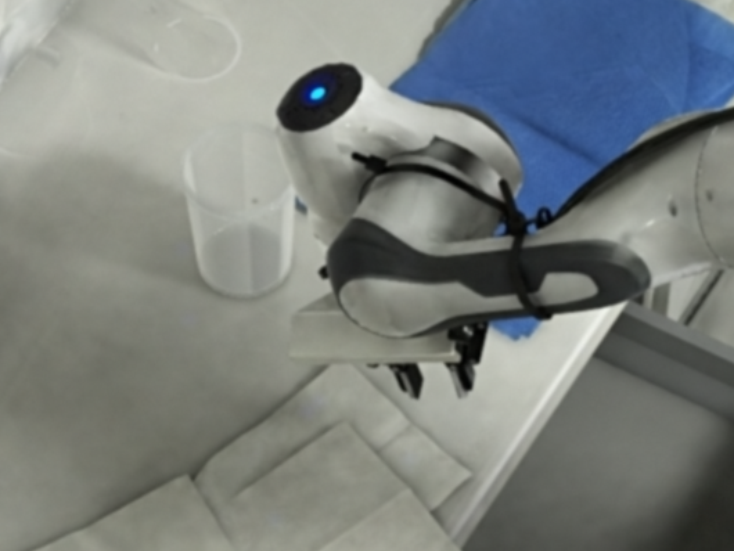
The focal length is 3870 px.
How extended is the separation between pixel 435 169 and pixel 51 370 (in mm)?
567

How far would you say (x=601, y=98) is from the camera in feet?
11.019

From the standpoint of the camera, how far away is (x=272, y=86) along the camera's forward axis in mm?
3408

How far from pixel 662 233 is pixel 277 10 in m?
0.886

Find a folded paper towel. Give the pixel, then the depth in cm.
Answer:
[341,515], 312.5 cm

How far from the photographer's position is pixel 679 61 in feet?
11.082

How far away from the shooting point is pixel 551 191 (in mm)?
3325

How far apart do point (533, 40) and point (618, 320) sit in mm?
259

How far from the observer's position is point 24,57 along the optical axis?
11.245 ft

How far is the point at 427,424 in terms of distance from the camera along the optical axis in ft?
10.468

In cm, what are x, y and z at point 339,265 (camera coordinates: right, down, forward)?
(-1.9, -0.7, 276.5)

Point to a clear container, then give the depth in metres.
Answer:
(252, 195), 3.284 metres

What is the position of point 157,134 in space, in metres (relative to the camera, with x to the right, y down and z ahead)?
(-0.183, -0.123, 3.376)

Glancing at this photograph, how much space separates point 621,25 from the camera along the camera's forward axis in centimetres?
341.0

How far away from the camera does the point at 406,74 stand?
341.2 centimetres

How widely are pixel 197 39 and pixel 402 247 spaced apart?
0.746 m
